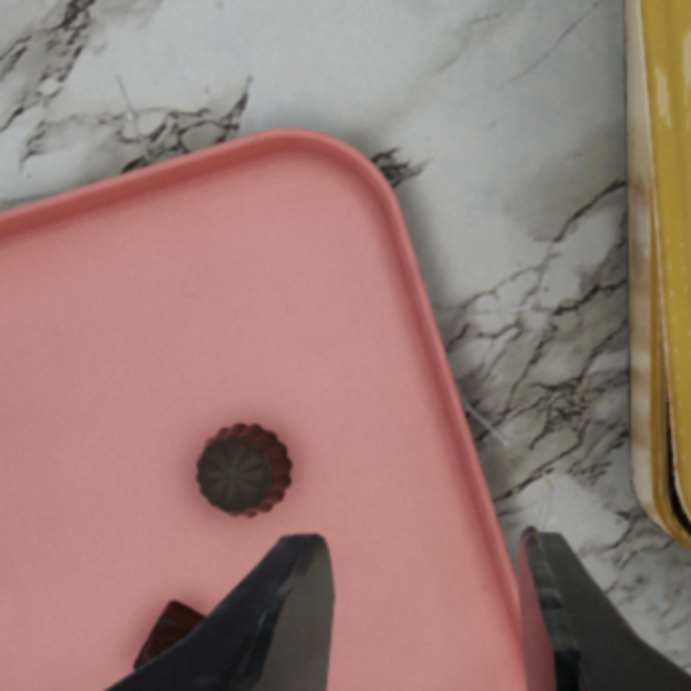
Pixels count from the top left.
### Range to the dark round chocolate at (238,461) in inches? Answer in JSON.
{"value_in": 14.2}

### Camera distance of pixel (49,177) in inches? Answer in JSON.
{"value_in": 15.4}

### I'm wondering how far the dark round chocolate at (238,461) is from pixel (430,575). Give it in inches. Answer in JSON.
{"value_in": 2.7}

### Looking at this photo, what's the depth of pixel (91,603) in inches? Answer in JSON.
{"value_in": 15.0}

